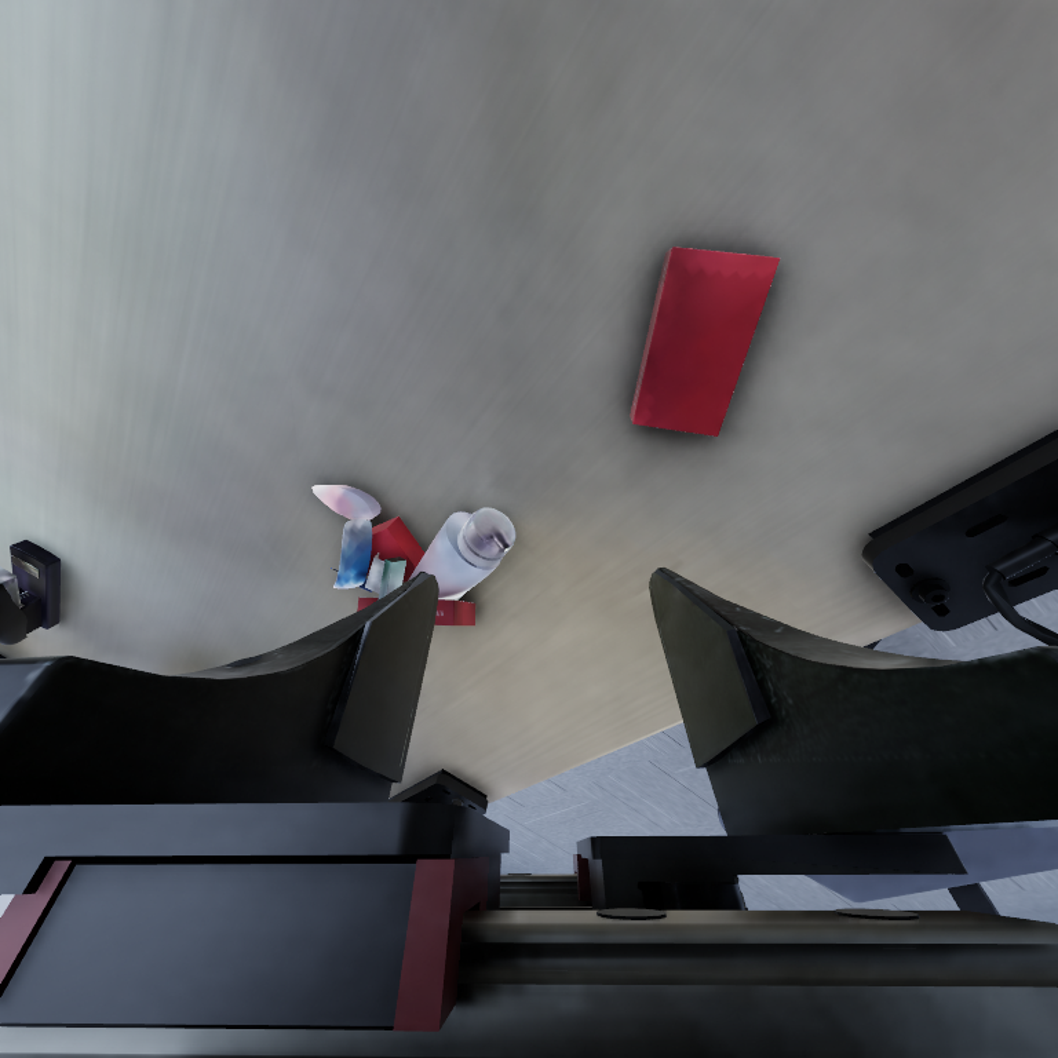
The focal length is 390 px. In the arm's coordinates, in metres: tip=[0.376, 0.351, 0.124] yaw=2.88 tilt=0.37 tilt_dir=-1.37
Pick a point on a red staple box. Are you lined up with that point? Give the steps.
Red staple box: at (712, 324)
Going straight down, the gripper lands at: (564, 474)
Gap right in the picture ≈ 0.062 m
Gap up in the picture ≈ 0.075 m
Picture right, in the arm's axes = (cos(yaw), sin(yaw)) = (cos(2.88), sin(2.88)) = (-0.966, 0.259)
Picture up, in the arm's axes = (-sin(yaw), cos(yaw)) = (-0.259, -0.966)
Move = gap right * picture right + gap up * picture up = 0.062 * (-0.966, 0.259) + 0.075 * (-0.259, -0.966) = (-0.079, -0.056) m
Target = tip + move = (0.376, 0.351) + (-0.079, -0.056) = (0.297, 0.295) m
Distance to move = sqrt((-0.079)^2 + (-0.056)^2) = 0.097 m
Lined up (within 0.02 m)? 0.097 >= 0.02, so no
